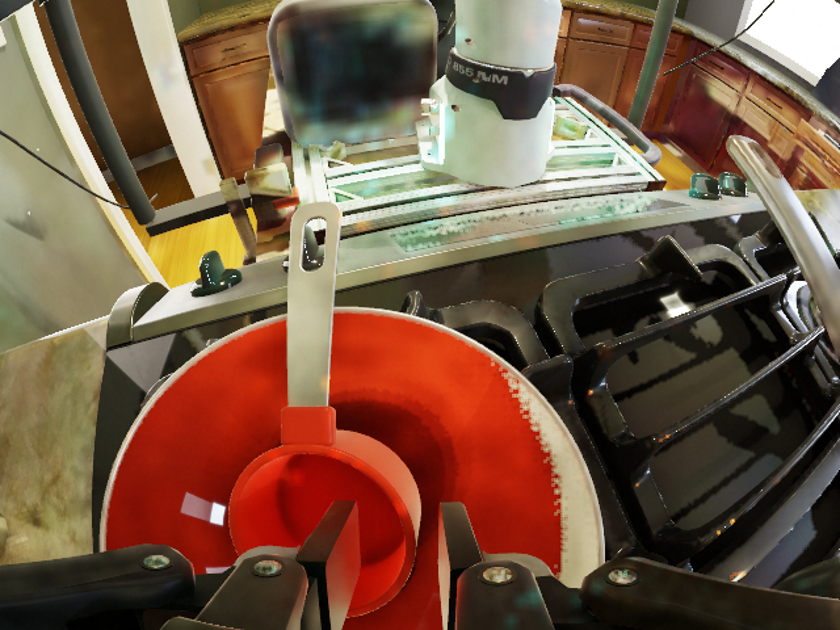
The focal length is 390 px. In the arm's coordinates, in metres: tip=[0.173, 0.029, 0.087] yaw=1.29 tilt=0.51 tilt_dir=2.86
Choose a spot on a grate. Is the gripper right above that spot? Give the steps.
Grate: at (750, 549)
Going straight down, the gripper lands at: (401, 541)
Error right in the image ≈ 0.173 m
Error up in the image ≈ -0.030 m
Image right, in the arm's axes = (cos(yaw), sin(yaw)) = (cos(1.29), sin(1.29)) = (0.277, 0.961)
Image up, in the arm's axes = (-sin(yaw), cos(yaw)) = (-0.961, 0.277)
Move = error right × image right + error up × image up = 0.173 × (0.277, 0.961) + (-0.030) × (-0.961, 0.277) = (0.077, 0.158) m
Target = tip + move = (0.173, 0.029) + (0.077, 0.158) = (0.250, 0.187) m
Length of the move = √(0.077² + 0.158²) = 0.176 m
Lined up (within 0.02 m)? 0.176 ≥ 0.02, so no
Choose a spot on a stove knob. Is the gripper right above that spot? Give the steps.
Stove knob: at (209, 264)
Going straight down, the gripper lands at: (401, 541)
Error right in the image ≈ -0.155 m
Error up in the image ≈ 0.183 m
Image right, in the arm's axes = (cos(yaw), sin(yaw)) = (cos(1.29), sin(1.29)) = (0.277, 0.961)
Image up, in the arm's axes = (-sin(yaw), cos(yaw)) = (-0.961, 0.277)
Move = error right × image right + error up × image up = -0.155 × (0.277, 0.961) + 0.183 × (-0.961, 0.277) = (-0.219, -0.098) m
Target = tip + move = (0.173, 0.029) + (-0.219, -0.098) = (-0.046, -0.069) m
Length of the move = √((-0.219)² + (-0.098)²) = 0.240 m
Lined up (within 0.02 m)? 0.240 ≥ 0.02, so no
